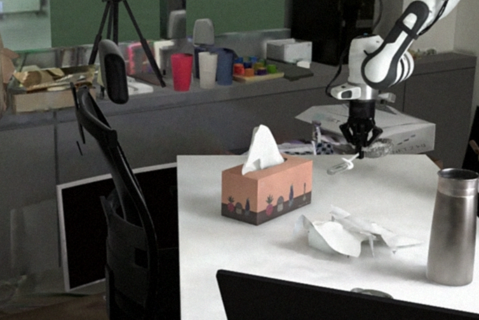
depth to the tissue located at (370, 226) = 2.1 m
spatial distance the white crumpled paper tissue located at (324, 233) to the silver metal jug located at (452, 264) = 0.3 m
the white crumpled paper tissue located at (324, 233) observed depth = 2.0 m
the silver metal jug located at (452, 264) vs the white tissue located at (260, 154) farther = the white tissue
